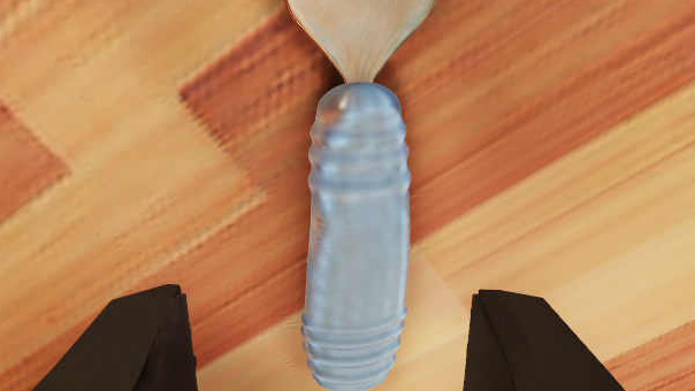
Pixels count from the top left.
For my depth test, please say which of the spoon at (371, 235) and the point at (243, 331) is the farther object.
I think the point at (243, 331).

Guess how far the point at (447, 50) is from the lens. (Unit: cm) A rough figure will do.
The depth is 12 cm.

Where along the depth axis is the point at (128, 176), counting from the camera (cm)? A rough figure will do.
13 cm from the camera.

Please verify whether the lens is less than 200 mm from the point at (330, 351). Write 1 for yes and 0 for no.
1

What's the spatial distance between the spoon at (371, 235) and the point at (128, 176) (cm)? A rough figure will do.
Estimated: 6 cm.

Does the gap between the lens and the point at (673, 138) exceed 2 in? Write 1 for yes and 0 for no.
1

